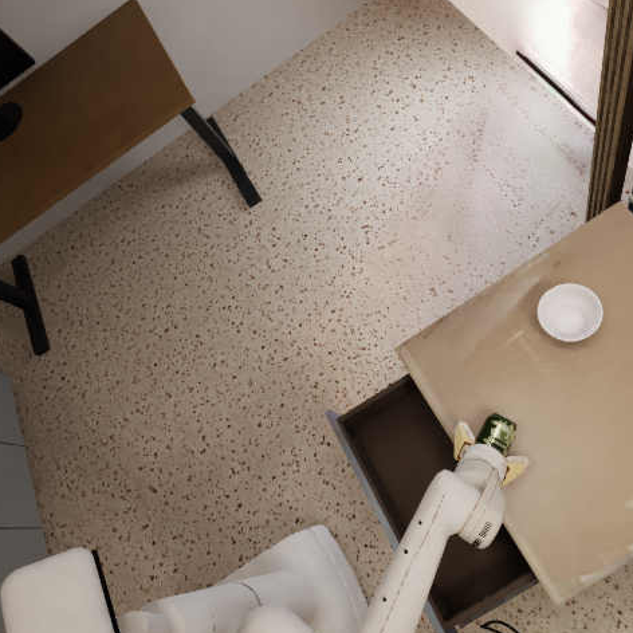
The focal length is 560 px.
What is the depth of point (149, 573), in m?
2.214
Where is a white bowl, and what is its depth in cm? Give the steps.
Location: (570, 314)
Edge pixels: (569, 284), (569, 341)
Apparent size = 341 - 284 = 57 px
Actual size ≈ 11.8 cm
Depth = focal length * actual size / apparent size = 560 * 11.8 / 57 = 115.9 cm
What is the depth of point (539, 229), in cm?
220.8
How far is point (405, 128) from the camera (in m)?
2.598
